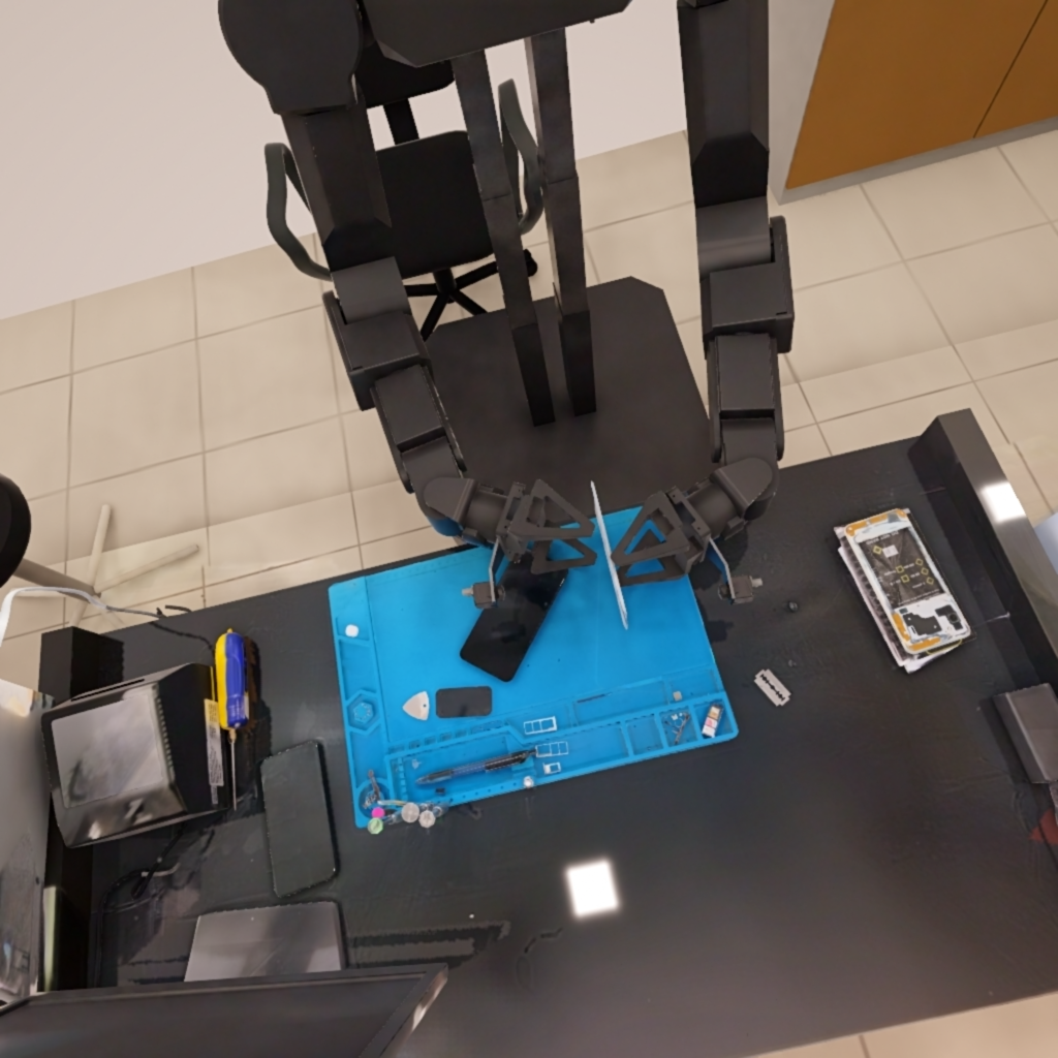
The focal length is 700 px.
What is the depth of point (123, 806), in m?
0.747
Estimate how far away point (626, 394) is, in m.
1.564
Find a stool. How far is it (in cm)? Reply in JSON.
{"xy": [18, 519], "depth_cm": 137.4}
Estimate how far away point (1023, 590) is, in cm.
76.7
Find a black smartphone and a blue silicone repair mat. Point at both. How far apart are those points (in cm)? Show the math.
Black smartphone: at (300, 765), depth ≈ 83.5 cm
Blue silicone repair mat: at (584, 634), depth ≈ 85.6 cm
Gap across the image ≈ 37.5 cm
Depth gap = 85.6 − 83.5 = 2.1 cm
Straight-line distance = √(gap across the image² + depth gap²) = √(37.5² + 2.1²) = 37.6 cm
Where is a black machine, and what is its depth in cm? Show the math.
Position in the image: (151, 771)
Opposite edges: (118, 683), (159, 827)
Apparent size = √((159 − 118)² + (827 − 683)²) = 150 px
Actual size ≈ 16.7 cm
Distance = focal length × actual size ÷ apparent size = 700 × 16.7 ÷ 150 = 77.9 cm
